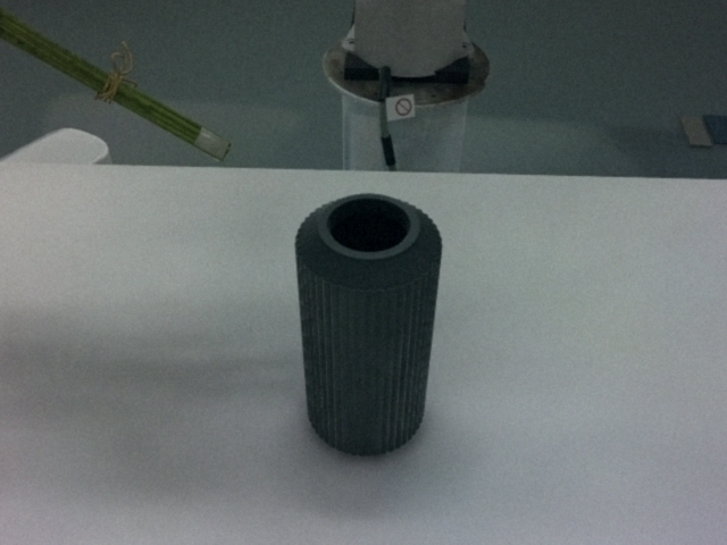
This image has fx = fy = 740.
Any idea how far the surface at x=620, y=513 is from the surface at x=556, y=390? Use centimetres.
Answer:
around 11.5cm
Distance from the dark grey vase at x=361, y=392 to the surface at x=439, y=148? Use centimetres.
Answer:
around 62.1cm
What's the 3D distance the surface at x=67, y=114 to the surface at x=610, y=308? Use centimetres.
Answer:
around 207.2cm
How much farther from the viewer is the surface at x=556, y=390 than the dark grey vase at x=361, y=392? Use centimetres.
Answer:
around 11.0cm
Which object lies further away from the lens, the surface at x=620, y=513 or the surface at x=67, y=114?
Answer:
the surface at x=67, y=114
